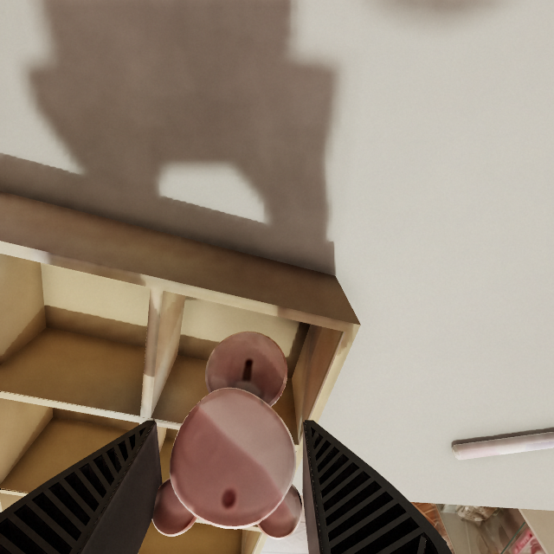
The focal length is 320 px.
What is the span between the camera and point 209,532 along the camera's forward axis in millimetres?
230

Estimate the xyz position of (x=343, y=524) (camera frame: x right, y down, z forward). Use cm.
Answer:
(1.4, 5.2, 6.6)

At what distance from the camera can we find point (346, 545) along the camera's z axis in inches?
2.51

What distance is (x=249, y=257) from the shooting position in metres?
0.152

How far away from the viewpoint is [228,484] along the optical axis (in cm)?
9.8

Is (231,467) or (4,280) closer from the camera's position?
(231,467)

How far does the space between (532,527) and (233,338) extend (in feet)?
5.950

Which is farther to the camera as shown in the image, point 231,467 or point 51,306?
point 51,306

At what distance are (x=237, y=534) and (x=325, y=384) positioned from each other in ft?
0.606

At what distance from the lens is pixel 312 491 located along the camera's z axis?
74mm

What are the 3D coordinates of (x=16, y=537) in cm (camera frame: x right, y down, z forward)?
(-5.5, 5.6, 6.7)

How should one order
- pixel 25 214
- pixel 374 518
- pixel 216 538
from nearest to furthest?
pixel 374 518 < pixel 25 214 < pixel 216 538

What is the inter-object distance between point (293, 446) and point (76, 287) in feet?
0.435

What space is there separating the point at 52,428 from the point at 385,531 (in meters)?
0.212

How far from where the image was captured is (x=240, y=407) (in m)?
0.110

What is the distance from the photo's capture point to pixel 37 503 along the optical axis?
73mm

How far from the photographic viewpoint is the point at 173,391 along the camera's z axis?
0.513 feet

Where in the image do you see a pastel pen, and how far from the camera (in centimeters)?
(543, 438), 20.8 centimeters
